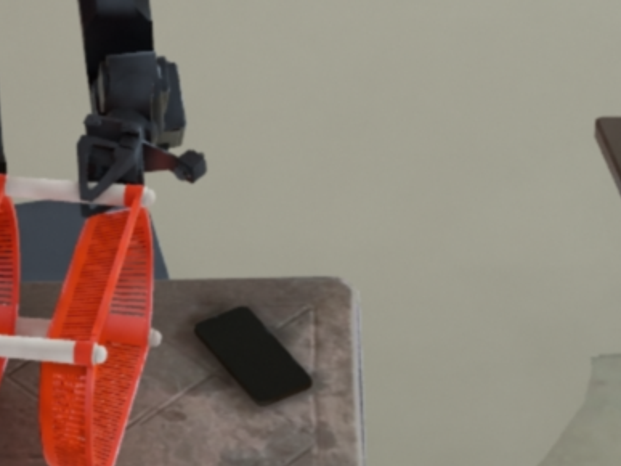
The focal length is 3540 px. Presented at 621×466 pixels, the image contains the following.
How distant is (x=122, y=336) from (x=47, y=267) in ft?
3.024

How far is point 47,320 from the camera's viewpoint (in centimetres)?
409.5

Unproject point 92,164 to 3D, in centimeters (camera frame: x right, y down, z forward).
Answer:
(-24.7, -7.7, 401.1)

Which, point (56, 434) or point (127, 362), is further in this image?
point (127, 362)

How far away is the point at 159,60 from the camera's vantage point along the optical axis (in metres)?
4.114

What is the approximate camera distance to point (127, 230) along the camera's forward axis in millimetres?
3897

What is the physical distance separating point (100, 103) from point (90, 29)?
0.352 feet

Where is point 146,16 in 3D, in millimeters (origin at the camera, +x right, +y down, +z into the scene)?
(-199, -262, 4297)

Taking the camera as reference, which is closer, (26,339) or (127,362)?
(26,339)

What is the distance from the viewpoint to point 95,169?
13.170ft

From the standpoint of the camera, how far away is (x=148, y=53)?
13.498ft

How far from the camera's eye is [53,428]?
12.416ft

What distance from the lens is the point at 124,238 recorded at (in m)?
3.885

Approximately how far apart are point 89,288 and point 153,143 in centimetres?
26.4

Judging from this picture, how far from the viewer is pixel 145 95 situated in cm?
404.2

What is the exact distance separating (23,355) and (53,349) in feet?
0.113
